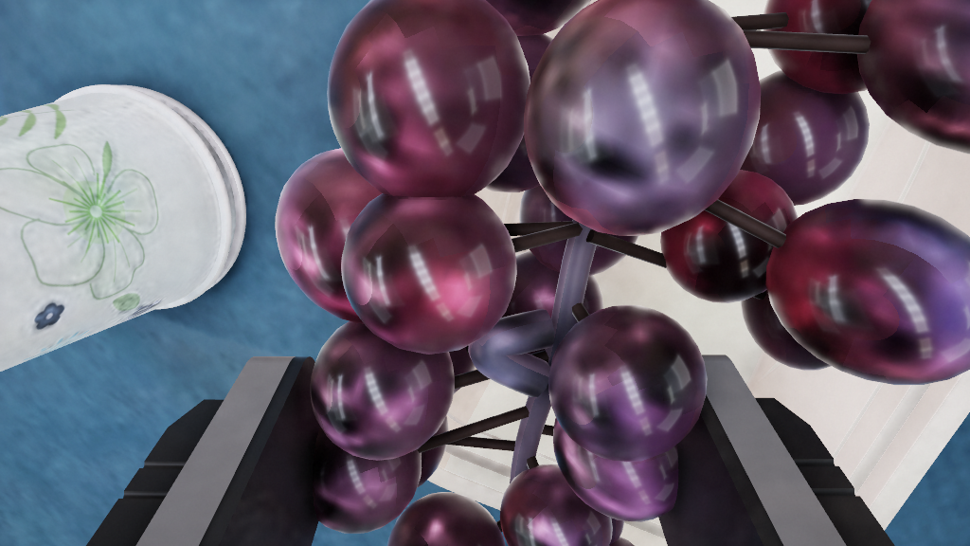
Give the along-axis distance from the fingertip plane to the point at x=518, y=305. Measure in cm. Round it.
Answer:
approximately 1 cm
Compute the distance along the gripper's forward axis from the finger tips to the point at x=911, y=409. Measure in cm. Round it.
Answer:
approximately 5 cm
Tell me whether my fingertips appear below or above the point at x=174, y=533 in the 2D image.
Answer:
above
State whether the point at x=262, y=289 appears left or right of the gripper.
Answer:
left
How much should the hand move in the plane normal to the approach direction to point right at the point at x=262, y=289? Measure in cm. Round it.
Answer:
left: 8 cm, then down: 5 cm
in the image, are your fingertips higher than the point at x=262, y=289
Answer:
no
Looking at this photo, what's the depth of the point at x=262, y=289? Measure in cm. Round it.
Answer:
approximately 22 cm
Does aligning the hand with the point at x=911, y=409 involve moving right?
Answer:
yes
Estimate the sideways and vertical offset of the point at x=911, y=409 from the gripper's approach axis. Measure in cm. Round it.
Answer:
right: 9 cm, then down: 3 cm
